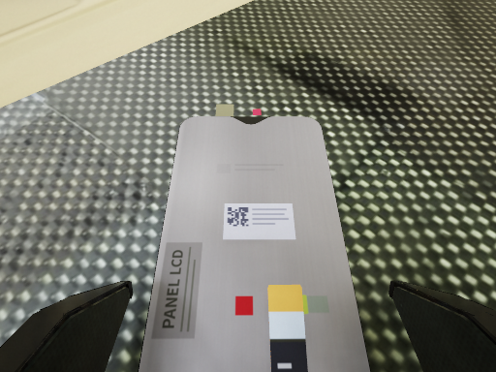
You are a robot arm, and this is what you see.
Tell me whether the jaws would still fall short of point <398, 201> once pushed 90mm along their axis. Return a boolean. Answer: False
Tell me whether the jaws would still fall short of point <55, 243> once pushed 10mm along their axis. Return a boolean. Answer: True
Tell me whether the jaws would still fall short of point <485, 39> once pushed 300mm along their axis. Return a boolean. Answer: False
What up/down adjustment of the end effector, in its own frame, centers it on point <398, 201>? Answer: Up by 15mm
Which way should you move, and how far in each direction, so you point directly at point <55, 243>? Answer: Left by 80mm and up by 3mm
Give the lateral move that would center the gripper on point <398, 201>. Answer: Right by 61mm
